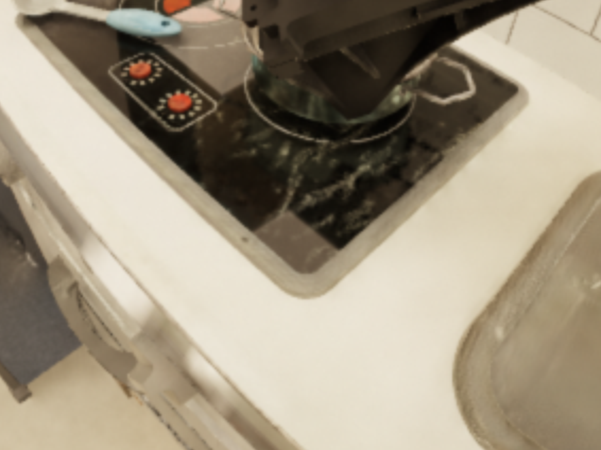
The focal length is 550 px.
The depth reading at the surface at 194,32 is 0.308 metres.
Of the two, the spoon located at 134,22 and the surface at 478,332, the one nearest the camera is the surface at 478,332.
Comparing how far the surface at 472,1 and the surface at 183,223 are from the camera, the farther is the surface at 183,223.
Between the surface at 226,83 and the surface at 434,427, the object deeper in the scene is the surface at 226,83.
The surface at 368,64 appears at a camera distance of 0.195 metres.
